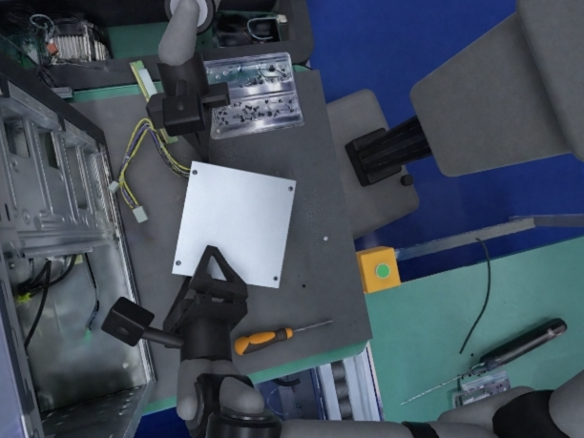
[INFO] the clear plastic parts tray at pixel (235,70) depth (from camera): 61.9cm
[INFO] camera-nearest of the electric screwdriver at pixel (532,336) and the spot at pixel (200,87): the spot at pixel (200,87)
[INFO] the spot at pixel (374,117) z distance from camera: 137.9cm
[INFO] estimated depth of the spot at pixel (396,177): 139.0cm
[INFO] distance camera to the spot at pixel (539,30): 36.3cm
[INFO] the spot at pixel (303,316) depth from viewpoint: 63.7cm
